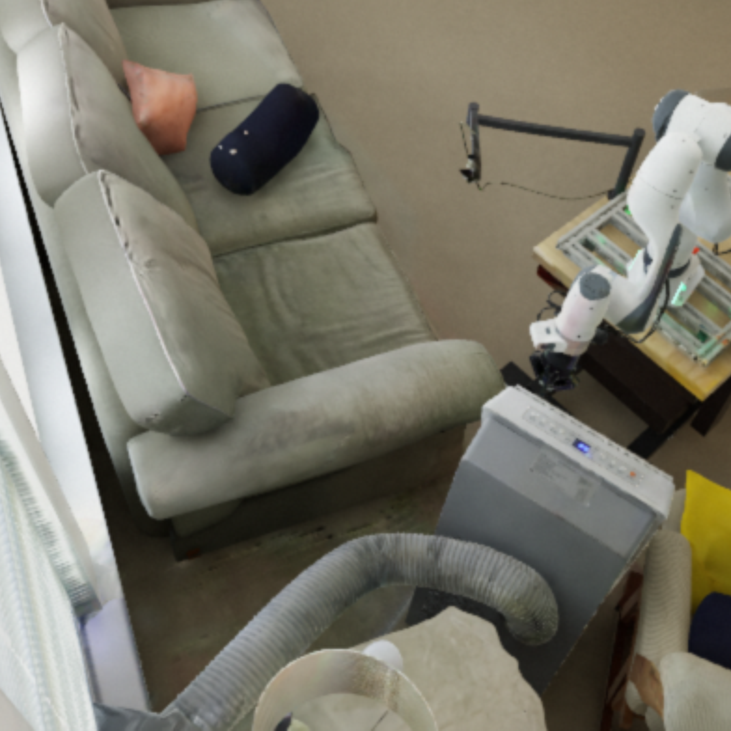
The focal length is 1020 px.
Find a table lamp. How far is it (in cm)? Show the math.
Pixel: (372, 683)
Edges: (264, 689), (419, 689)
Size in the image = 419 - 264 = 155 px
Actual size ~ 25.4 cm
Depth = focal length * actual size / size in the image = 1020 * 25.4 / 155 = 167.1 cm
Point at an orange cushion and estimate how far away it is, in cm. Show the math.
Pixel: (170, 109)
Edges: (157, 69), (175, 152)
Size in the image = sqrt((175 - 157)**2 + (152 - 69)**2) = 85 px
Actual size ~ 26.2 cm
Depth = focal length * actual size / size in the image = 1020 * 26.2 / 85 = 314.4 cm
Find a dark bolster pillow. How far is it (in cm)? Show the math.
Pixel: (267, 144)
Edges: (245, 119), (288, 163)
Size in the image = sqrt((288 - 245)**2 + (163 - 119)**2) = 62 px
Actual size ~ 18.6 cm
Depth = focal length * actual size / size in the image = 1020 * 18.6 / 62 = 306.0 cm
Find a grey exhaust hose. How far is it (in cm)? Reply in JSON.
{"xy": [530, 616], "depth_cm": 237.3}
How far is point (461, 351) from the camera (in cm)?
264.8
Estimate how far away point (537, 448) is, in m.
2.376
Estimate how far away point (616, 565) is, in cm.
231.1
